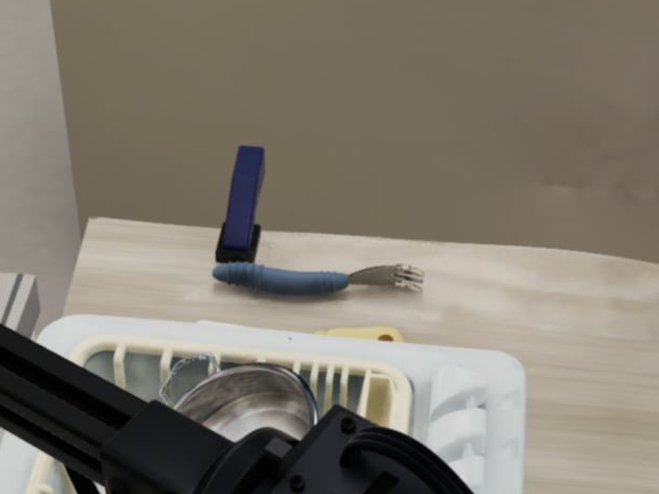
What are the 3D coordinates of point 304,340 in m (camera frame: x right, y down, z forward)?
(-0.014, 0.052, 0.865)

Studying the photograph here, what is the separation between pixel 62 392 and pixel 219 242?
579mm

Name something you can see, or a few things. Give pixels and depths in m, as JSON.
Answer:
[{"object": "blue handled fork", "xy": [288, 283], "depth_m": 0.992}, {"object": "yellow dish rack", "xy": [388, 396], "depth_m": 0.838}]

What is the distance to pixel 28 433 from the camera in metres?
0.453

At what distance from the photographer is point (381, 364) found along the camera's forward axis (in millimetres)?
844

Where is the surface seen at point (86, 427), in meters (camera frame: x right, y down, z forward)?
(-0.068, 0.050, 0.435)

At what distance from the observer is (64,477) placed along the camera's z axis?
81.0 cm

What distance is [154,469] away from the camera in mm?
420

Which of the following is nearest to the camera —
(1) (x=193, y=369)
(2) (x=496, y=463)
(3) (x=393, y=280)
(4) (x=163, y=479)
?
(4) (x=163, y=479)

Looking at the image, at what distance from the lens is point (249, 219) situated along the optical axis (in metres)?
1.029

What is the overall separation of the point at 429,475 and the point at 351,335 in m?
0.572

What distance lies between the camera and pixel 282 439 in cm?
41.8

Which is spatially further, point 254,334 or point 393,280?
point 393,280

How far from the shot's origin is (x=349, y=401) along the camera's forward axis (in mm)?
866

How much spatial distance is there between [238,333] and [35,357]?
41.4 centimetres

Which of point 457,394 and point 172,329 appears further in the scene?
point 172,329

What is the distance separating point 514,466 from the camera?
31.56 inches

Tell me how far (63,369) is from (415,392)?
0.408 meters
